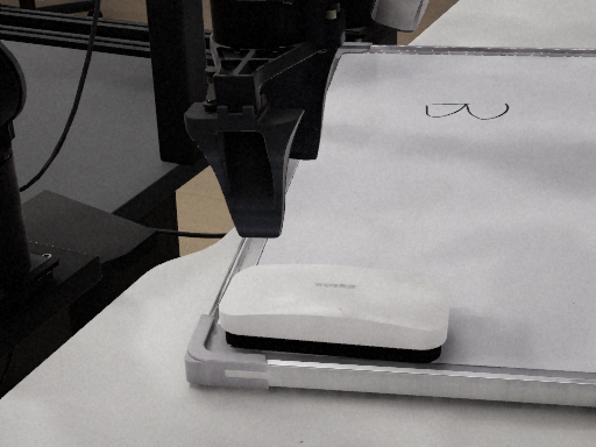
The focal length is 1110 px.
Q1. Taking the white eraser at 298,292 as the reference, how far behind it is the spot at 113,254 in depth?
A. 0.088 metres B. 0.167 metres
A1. B. 0.167 metres

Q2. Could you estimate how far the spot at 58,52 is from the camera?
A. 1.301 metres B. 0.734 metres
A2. A. 1.301 metres

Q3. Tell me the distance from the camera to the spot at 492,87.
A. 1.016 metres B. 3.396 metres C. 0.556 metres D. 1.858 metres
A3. A. 1.016 metres

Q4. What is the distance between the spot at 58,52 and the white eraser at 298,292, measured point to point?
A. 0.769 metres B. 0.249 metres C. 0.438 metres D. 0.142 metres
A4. A. 0.769 metres

